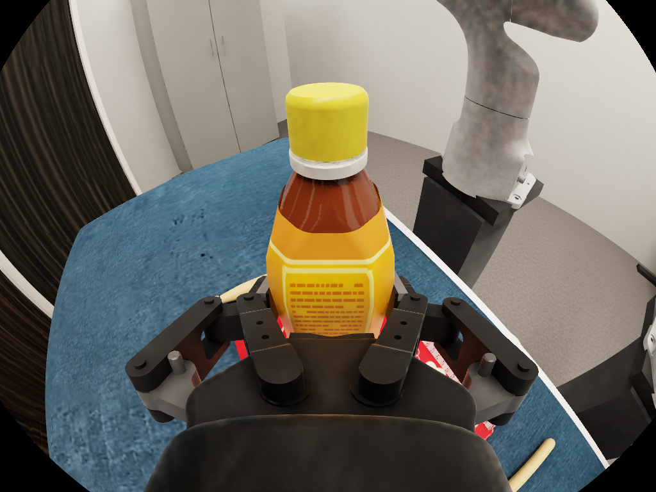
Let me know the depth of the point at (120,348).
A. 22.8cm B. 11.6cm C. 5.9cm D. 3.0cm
A
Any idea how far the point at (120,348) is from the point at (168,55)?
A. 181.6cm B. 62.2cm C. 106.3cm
A
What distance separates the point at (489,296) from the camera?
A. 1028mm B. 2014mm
A
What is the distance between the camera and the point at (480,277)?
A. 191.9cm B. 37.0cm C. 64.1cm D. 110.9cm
D
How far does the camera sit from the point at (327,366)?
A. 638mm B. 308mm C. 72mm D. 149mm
C
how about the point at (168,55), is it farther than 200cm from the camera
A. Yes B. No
B
